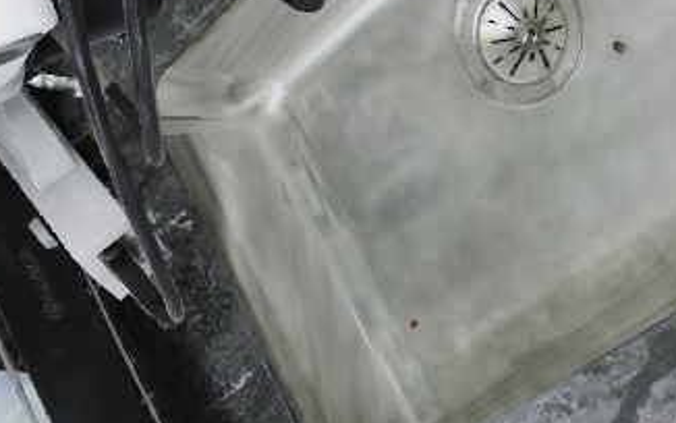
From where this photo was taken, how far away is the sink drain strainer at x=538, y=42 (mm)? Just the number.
949

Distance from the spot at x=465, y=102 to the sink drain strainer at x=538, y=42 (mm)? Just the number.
79

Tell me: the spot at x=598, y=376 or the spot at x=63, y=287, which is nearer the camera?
spot at x=598, y=376

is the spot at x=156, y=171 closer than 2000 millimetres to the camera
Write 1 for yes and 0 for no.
1

